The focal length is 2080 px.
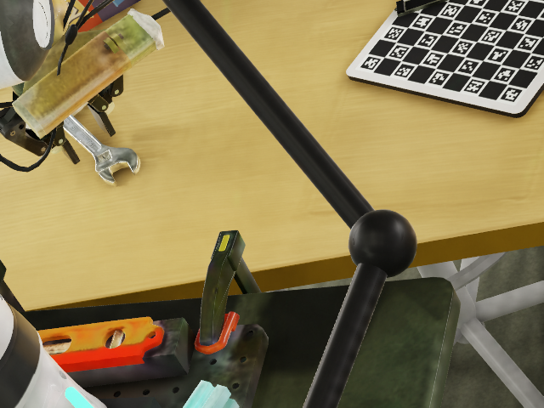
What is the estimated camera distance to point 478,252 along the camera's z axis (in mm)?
1754

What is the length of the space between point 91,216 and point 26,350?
1.670 feet

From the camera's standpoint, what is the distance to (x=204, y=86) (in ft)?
6.621

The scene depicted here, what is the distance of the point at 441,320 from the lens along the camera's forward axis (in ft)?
5.132

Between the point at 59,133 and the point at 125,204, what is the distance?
0.092m

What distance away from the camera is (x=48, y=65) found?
5.986 feet

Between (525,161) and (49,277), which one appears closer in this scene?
(525,161)

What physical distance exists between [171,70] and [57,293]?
0.283 metres

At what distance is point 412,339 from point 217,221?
36.0 cm

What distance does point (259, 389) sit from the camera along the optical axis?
5.211 feet

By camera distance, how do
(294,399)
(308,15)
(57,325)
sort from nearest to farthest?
(294,399)
(57,325)
(308,15)

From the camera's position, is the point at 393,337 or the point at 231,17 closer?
the point at 393,337

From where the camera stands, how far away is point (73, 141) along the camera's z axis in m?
2.041

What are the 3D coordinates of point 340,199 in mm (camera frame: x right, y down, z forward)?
(39, -3, 1199)

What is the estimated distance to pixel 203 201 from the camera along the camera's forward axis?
1.902 m

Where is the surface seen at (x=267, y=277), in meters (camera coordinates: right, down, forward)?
(-0.004, 0.064, 1.816)

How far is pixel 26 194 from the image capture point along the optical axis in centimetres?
201.3
